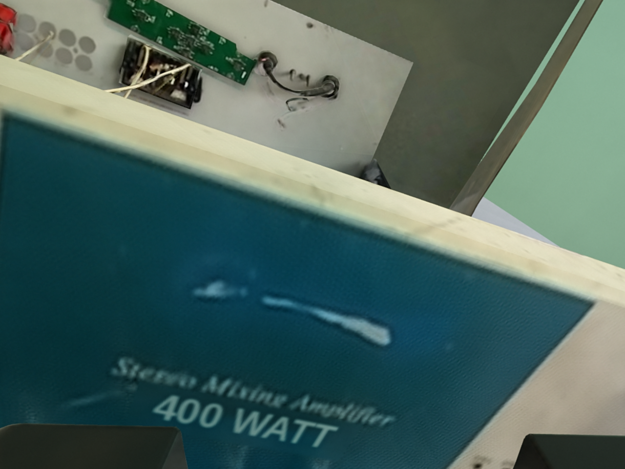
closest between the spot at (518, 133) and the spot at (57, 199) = spot at (57, 199)
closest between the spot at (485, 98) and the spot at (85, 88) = spot at (85, 88)
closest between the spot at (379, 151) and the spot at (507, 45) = spot at (507, 45)
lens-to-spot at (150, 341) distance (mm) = 113
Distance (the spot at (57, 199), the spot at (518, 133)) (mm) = 355
